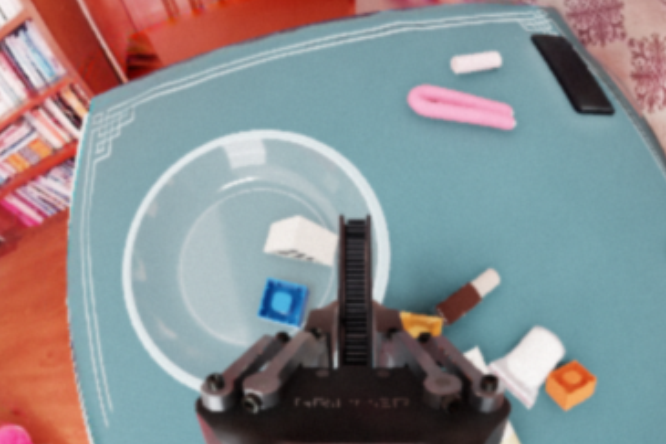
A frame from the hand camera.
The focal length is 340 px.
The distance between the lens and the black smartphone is 40.1 centimeters.
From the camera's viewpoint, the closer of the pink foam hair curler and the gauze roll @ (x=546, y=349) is the gauze roll.
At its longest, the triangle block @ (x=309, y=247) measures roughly 5.9 centimeters.
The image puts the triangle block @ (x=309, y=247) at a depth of 26.5 centimeters.
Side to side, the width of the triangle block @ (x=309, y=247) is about 3.3 centimeters.
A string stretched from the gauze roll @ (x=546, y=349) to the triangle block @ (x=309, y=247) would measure 20.6 centimeters.
